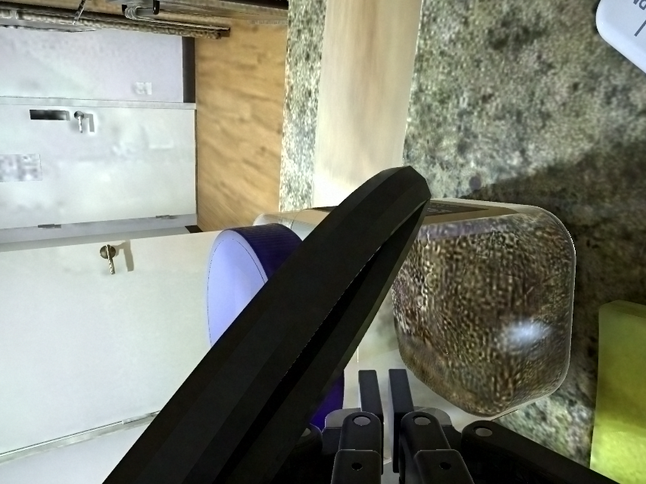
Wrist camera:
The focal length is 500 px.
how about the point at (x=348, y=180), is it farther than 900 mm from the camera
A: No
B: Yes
A
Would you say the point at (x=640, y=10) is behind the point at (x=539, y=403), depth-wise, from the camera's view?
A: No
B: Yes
A
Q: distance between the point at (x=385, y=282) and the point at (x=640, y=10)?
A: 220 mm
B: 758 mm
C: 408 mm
A
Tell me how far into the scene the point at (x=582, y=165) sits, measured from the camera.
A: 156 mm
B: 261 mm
B
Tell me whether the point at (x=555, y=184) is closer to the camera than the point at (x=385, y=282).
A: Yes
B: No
B
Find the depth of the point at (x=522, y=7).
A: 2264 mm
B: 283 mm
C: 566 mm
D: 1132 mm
B
